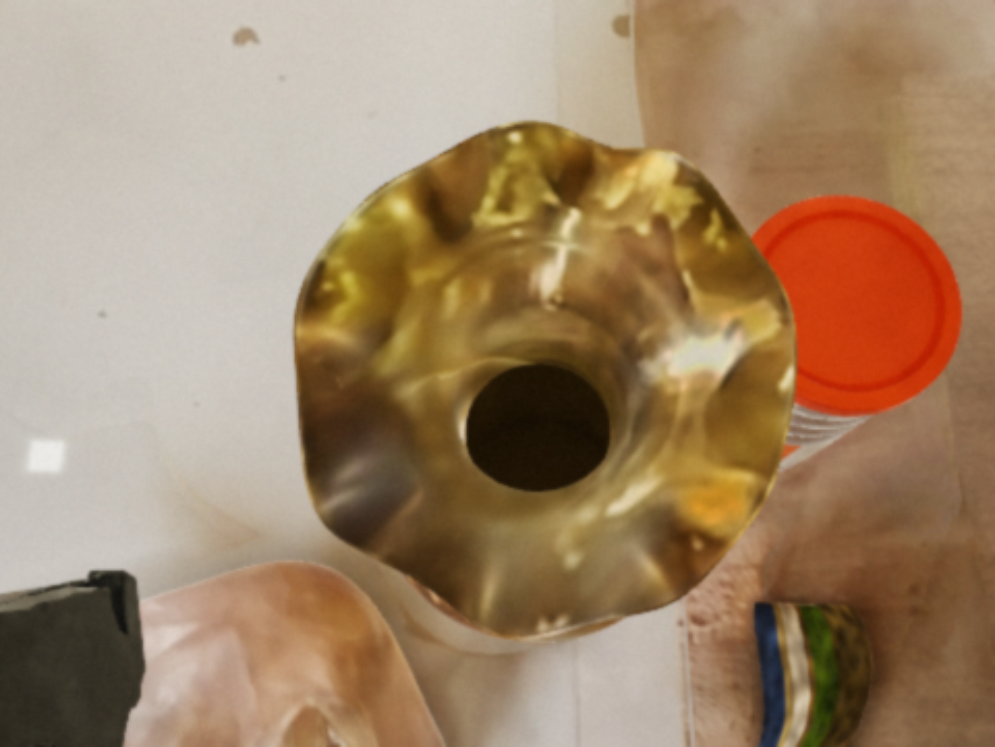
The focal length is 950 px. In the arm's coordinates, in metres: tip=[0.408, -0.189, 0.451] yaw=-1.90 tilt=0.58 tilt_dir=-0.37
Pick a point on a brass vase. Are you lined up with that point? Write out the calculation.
Brass vase: at (469, 420)
Going straight down, the gripper lands at: (558, 648)
Error right in the picture ≈ -0.040 m
Error up in the picture ≈ 0.093 m
Picture right, in the arm's axes = (cos(yaw), sin(yaw)) = (cos(-1.90), sin(-1.90)) = (-0.323, -0.946)
Picture up, in the arm's axes = (-sin(yaw), cos(yaw)) = (0.946, -0.323)
Move = error right × picture right + error up × picture up = -0.040 × (-0.323, -0.946) + 0.093 × (0.946, -0.323) = (0.101, 0.008) m
Target = tip + move = (0.408, -0.189) + (0.101, 0.008) = (0.509, -0.181) m
Distance to move = √(0.101² + 0.008²) = 0.101 m
Lined up (within 0.02 m)? 0.101 ≥ 0.02, so no
